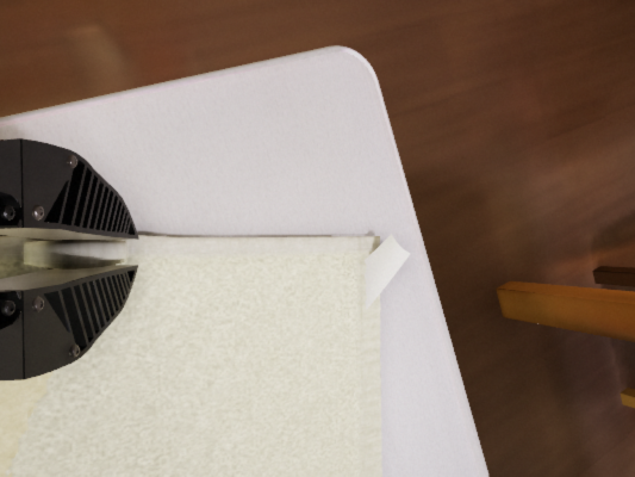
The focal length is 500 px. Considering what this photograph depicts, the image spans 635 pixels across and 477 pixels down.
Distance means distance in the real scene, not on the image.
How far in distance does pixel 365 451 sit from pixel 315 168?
14.0 centimetres

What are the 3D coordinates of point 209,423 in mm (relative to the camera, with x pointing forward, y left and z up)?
(207, 46, -78)

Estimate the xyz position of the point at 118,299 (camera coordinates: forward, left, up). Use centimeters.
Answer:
(16.8, 6.8, -2.1)

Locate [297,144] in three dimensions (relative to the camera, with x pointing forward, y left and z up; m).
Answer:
(0.232, 0.010, 0.044)

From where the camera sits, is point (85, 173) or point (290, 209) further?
point (290, 209)

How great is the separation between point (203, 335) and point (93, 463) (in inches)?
2.42

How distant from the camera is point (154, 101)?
20.1 centimetres

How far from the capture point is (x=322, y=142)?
0.238 m

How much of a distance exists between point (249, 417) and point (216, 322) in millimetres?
45

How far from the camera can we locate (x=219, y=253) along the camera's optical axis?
0.689ft

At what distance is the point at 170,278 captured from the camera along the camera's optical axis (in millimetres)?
199

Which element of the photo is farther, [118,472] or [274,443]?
[274,443]

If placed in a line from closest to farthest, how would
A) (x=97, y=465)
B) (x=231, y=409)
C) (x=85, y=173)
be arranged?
(x=85, y=173) < (x=97, y=465) < (x=231, y=409)

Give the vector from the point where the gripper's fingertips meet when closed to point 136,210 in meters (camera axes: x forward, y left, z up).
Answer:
(0.017, -0.006, 0.017)

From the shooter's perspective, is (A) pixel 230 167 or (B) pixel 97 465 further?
(A) pixel 230 167

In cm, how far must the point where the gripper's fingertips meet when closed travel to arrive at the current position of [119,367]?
4.6

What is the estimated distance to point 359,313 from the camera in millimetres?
244

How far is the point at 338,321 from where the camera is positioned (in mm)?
237

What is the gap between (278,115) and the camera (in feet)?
0.746

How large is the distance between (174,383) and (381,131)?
0.510 ft

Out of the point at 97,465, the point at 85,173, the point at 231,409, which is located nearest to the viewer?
the point at 85,173

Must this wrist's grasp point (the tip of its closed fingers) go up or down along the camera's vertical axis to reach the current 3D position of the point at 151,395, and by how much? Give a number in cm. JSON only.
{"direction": "down", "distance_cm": 5.7}

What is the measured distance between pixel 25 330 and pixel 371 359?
16.5 cm

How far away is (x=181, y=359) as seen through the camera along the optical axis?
7.95 inches

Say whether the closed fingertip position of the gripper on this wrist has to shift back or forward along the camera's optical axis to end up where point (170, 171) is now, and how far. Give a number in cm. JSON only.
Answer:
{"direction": "forward", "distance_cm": 2.3}

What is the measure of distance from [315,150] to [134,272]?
0.103 m

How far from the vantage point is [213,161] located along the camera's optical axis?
21.3cm
